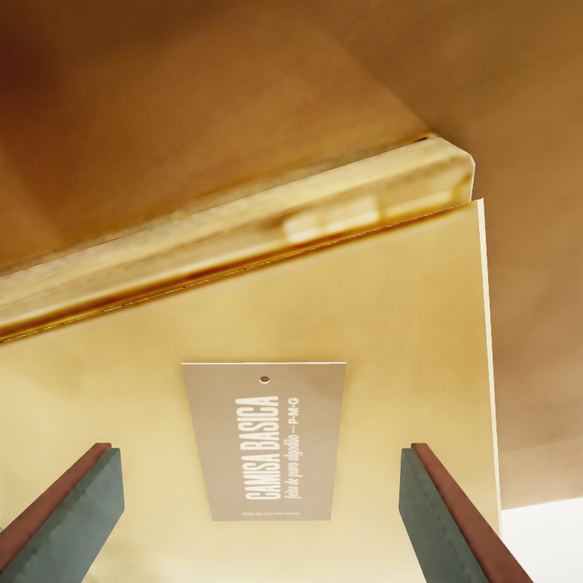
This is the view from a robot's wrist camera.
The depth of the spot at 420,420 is 13 cm.
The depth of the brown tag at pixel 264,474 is 14 cm.
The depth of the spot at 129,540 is 17 cm.
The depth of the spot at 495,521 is 16 cm.
